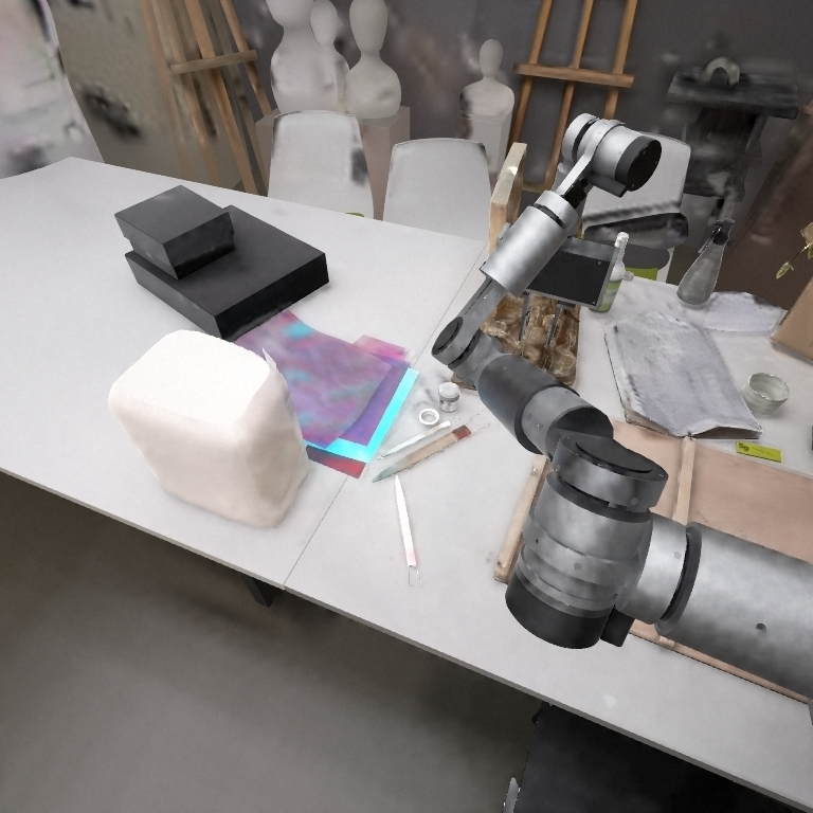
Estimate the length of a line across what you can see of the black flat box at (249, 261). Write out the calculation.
True size ~ 39.3 cm
Edges: (167, 303), (297, 238)
Size in pixels = sqrt((297 - 167)**2 + (303 - 238)**2) = 145 px
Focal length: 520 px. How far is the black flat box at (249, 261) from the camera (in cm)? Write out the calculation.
Depth = focal length * true size / size in pixels = 520 * 39.3 / 145 = 140.9 cm
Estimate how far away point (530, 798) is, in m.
1.033
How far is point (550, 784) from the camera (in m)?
1.047
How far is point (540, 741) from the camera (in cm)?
109.6
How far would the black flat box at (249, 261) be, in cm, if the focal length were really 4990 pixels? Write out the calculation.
Depth = focal length * true size / size in pixels = 4990 * 39.3 / 145 = 1352.5 cm
